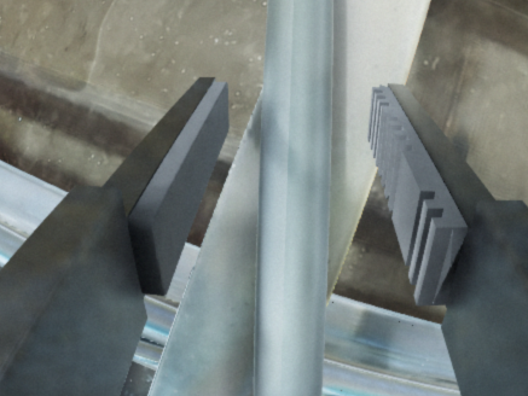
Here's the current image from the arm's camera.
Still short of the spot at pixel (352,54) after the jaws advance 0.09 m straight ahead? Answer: No
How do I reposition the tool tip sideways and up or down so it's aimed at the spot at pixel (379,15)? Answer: 0.024 m to the right and 0.015 m up to line up with the spot at pixel (379,15).
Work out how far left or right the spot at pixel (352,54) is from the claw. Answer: Close to 0.015 m to the right.
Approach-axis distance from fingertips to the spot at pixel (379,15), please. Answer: About 0.044 m along the axis.
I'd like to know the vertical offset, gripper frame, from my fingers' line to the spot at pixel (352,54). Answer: It's 0.004 m up.
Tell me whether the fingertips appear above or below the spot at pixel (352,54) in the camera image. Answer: In the camera image, the fingertips are below the spot at pixel (352,54).
